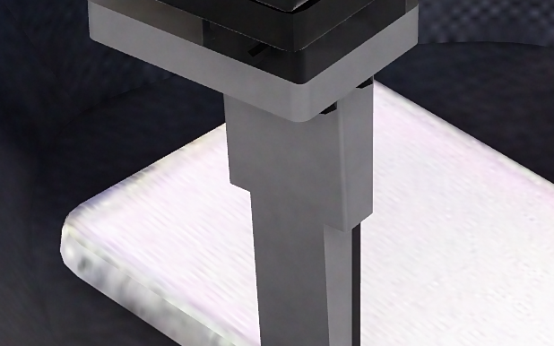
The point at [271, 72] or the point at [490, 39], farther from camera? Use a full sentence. Between the point at [271, 72] and the point at [490, 39], the more distant from the lens is the point at [490, 39].
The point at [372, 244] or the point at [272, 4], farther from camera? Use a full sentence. Between the point at [372, 244] and the point at [272, 4], the more distant from the lens is the point at [372, 244].
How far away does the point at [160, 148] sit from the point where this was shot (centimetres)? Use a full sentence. In this image, the depth of the point at [160, 148] is roughly 52.9 cm.
